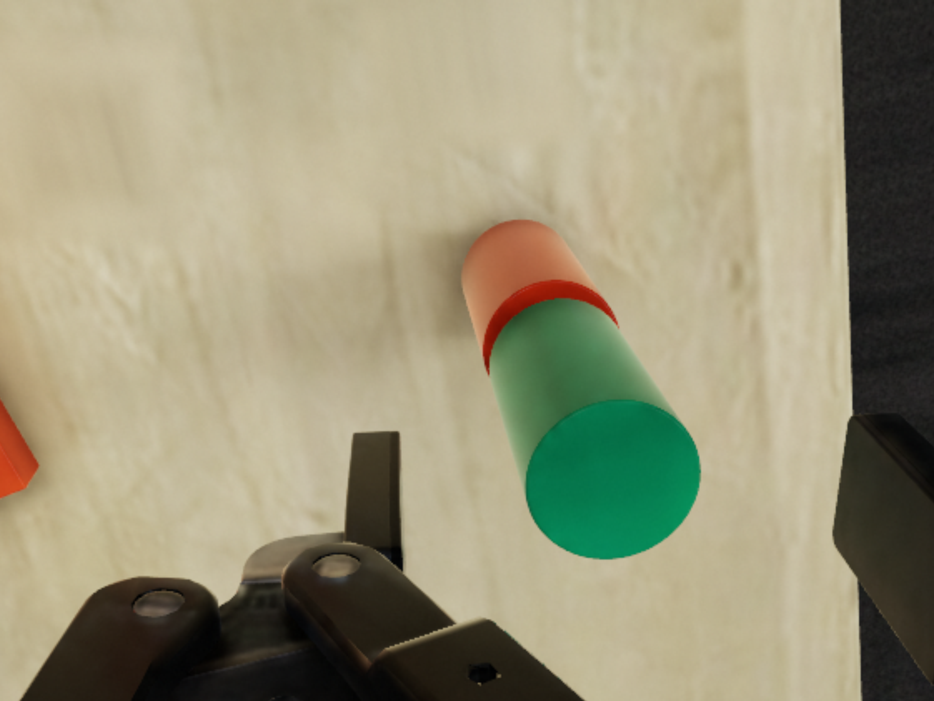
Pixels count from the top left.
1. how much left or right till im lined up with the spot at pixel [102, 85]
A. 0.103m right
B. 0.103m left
B. 0.103m left
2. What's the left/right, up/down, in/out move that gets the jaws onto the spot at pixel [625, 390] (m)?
0.005m right / 0.005m up / 0.018m forward.
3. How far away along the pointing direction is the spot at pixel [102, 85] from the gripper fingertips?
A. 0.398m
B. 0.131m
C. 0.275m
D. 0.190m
B. 0.131m
